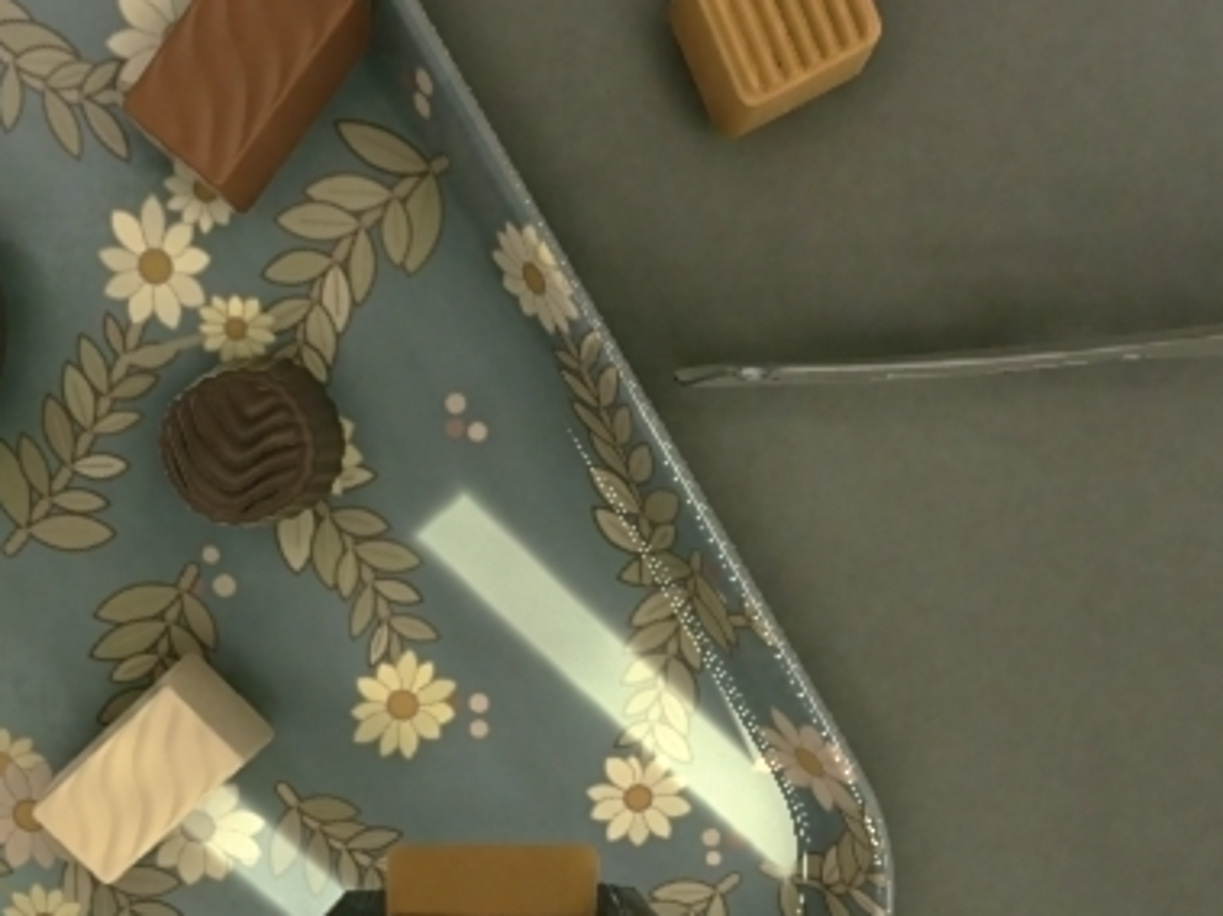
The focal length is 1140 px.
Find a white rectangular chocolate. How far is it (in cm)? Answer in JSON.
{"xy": [140, 749], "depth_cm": 18.5}
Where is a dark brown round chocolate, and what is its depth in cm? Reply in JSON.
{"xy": [211, 440], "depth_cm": 17.0}
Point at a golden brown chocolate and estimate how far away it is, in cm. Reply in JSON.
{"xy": [753, 37], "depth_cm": 16.4}
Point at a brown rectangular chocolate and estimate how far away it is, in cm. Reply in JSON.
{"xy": [240, 33], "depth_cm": 16.0}
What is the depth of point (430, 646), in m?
0.20
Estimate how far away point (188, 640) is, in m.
0.20
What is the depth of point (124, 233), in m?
0.18
